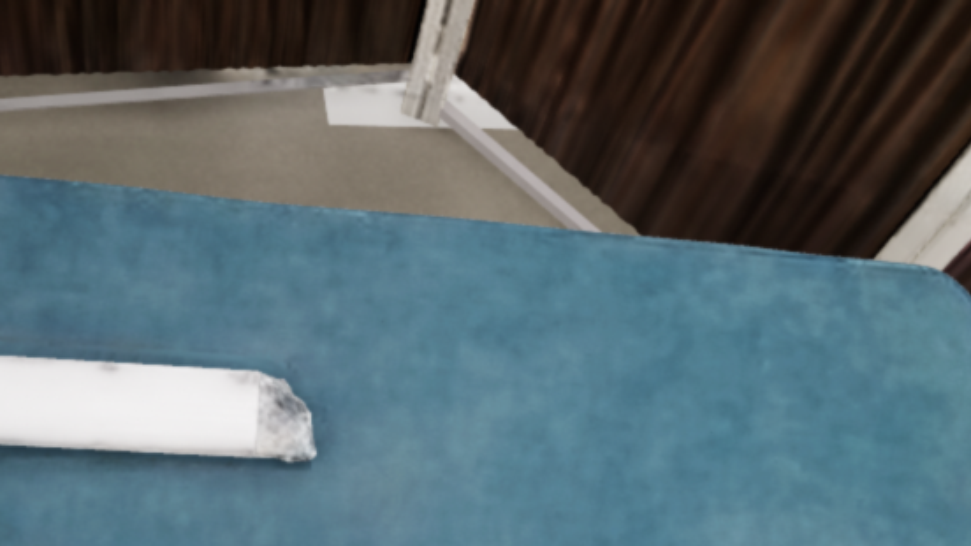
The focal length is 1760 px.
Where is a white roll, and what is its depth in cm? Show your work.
Pixel: (60, 402)
Edges: (148, 452), (153, 364)
Size in the image = sqrt((153 - 148)^2 + (452 - 364)^2) = 88 px
Actual size: about 5.5 cm
Depth = focal length * actual size / size in the image = 1760 * 5.5 / 88 = 110.0 cm
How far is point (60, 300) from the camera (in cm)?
113.5
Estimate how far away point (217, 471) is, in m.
1.111
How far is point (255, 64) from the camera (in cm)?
194.2
